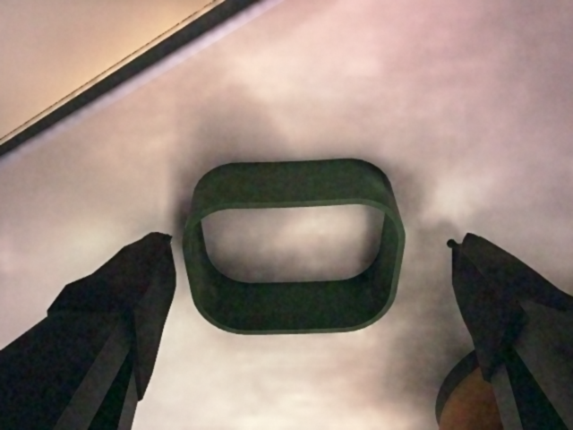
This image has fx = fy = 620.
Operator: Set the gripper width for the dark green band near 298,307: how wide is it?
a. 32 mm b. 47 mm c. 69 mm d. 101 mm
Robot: b. 47 mm
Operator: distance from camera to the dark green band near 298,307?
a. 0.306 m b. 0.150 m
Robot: b. 0.150 m
